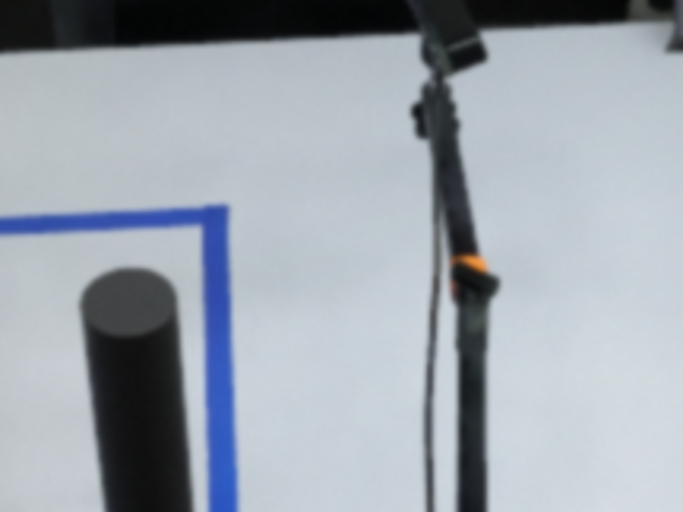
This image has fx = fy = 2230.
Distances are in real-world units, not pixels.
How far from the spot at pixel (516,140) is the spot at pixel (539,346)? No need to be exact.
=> 1 foot.
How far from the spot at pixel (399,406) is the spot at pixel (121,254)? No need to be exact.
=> 1 foot.
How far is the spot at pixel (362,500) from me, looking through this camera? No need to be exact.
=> 6 feet.
